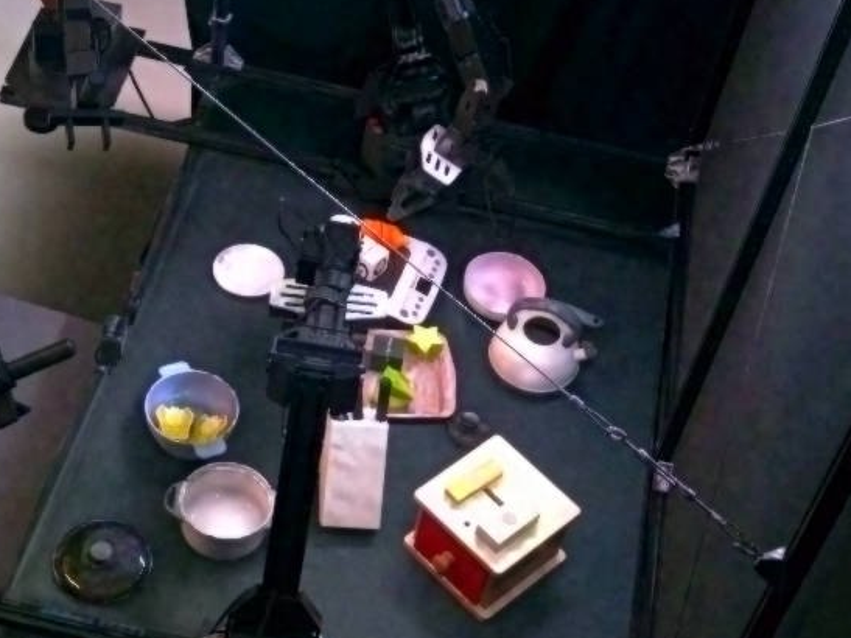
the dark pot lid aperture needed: 0.12m
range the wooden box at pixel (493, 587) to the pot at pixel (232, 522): 0.34m
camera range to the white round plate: 2.46m
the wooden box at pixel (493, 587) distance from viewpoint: 2.10m
